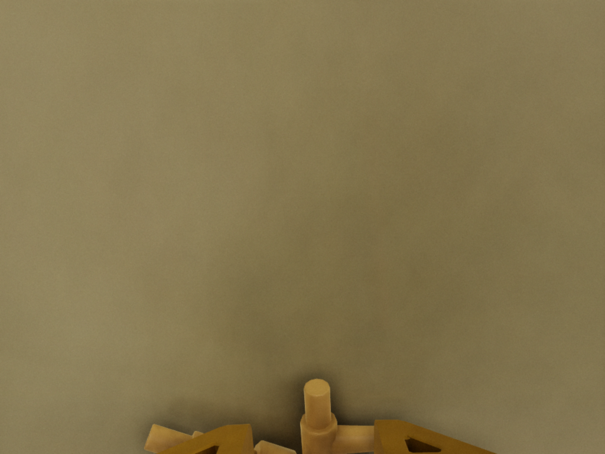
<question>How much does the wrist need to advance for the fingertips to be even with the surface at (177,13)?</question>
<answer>The fingertips would come level with the surface at (177,13) after a forward move of 0.012 metres.</answer>
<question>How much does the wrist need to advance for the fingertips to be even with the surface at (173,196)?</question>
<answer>The fingertips would come level with the surface at (173,196) after a forward move of 0.012 metres.</answer>
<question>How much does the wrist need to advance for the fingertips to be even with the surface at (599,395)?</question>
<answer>The fingertips would come level with the surface at (599,395) after a forward move of 0.012 metres.</answer>
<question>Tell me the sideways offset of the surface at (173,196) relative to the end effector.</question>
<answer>I need to move sideways to line up with the surface at (173,196), and the move is 0.024 metres to the left.</answer>
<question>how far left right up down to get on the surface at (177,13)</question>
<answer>Centering the claw on the surface at (177,13) means moving it 0.020 metres to the left and 0.069 metres up.</answer>
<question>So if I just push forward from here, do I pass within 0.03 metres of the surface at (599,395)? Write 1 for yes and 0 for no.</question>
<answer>0</answer>
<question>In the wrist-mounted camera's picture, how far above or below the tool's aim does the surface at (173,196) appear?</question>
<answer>In the gripper frame, the vertical correction needed to align with the surface at (173,196) is 0.041 metres up.</answer>
